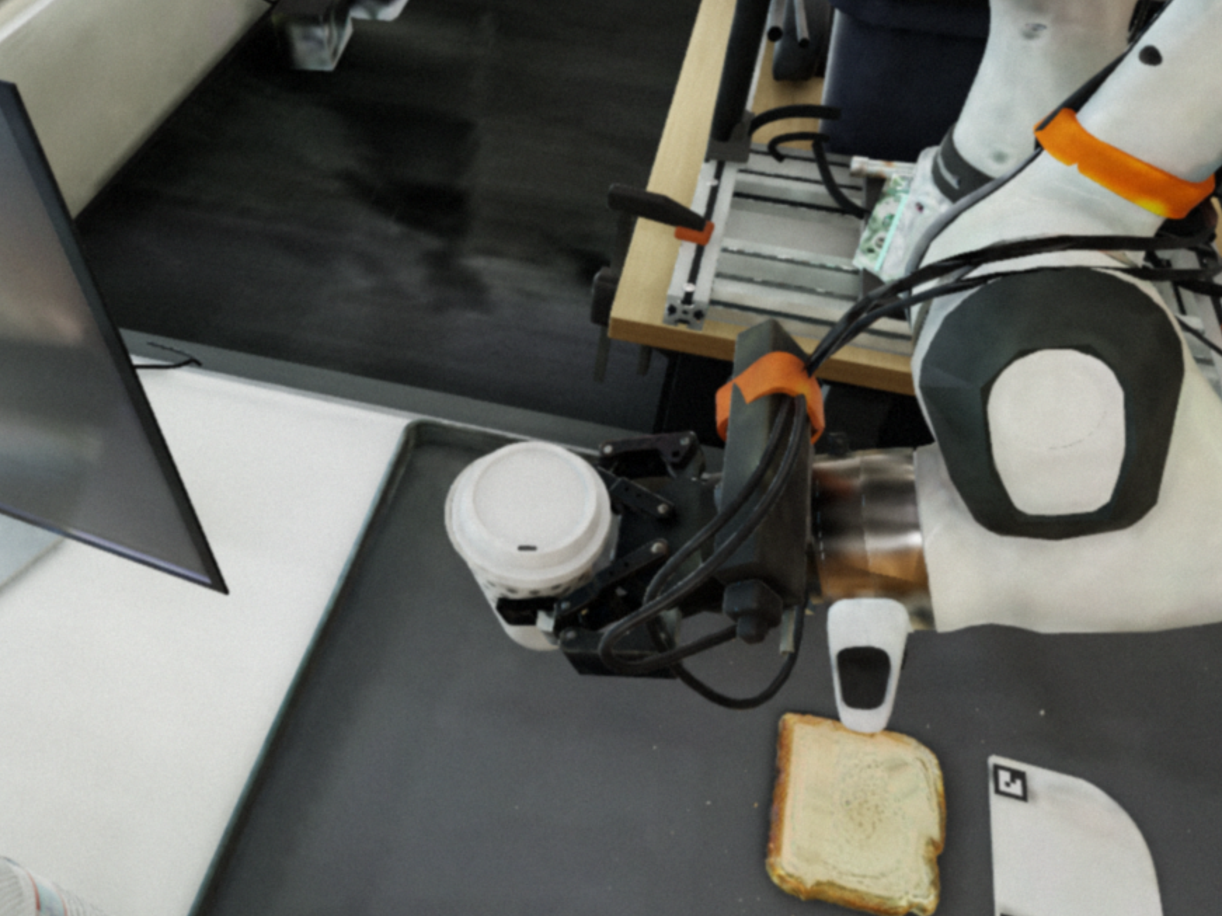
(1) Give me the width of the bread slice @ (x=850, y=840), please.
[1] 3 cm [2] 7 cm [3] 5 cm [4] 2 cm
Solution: 2
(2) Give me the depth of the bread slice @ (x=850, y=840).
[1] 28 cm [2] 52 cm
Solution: 2
